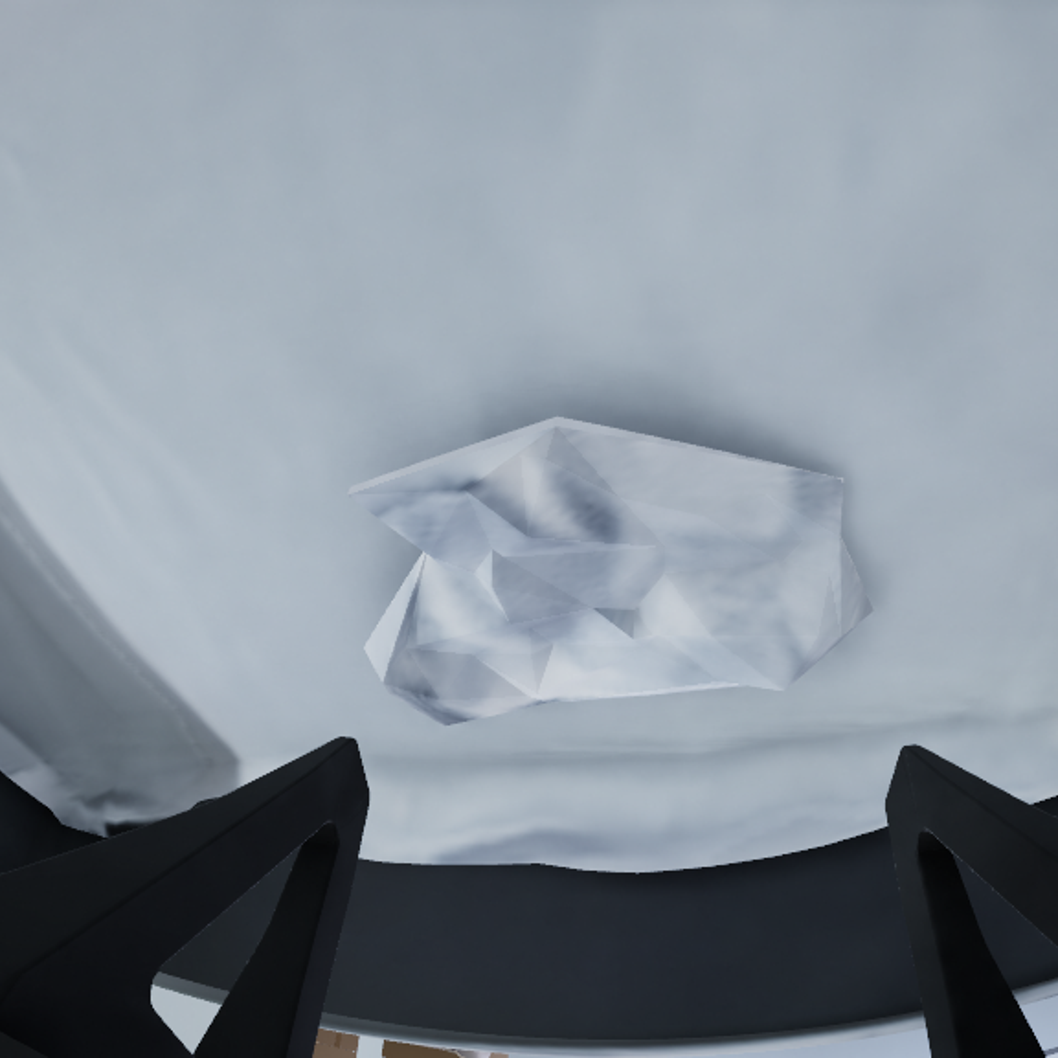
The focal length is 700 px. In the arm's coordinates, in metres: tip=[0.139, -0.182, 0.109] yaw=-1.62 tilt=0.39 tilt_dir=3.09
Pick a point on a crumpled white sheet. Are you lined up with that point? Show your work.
Crumpled white sheet: at (592, 548)
Going straight down, the gripper lands at: (631, 598)
Gap right in the image ≈ -0.007 m
Gap up in the image ≈ 0.020 m
Image right, in the arm's axes = (cos(yaw), sin(yaw)) = (cos(-1.62), sin(-1.62)) = (-0.049, -0.999)
Image up, in the arm's axes = (-sin(yaw), cos(yaw)) = (0.999, -0.049)
Move = gap right * image right + gap up * image up = -0.007 * (-0.049, -0.999) + 0.020 * (0.999, -0.049) = (0.020, 0.006) m
Target = tip + move = (0.139, -0.182) + (0.020, 0.006) = (0.159, -0.176) m
Length of the move = sqrt(0.020^2 + 0.006^2) = 0.021 m
Lined up (within 0.02 m)? 0.021 >= 0.02, so no
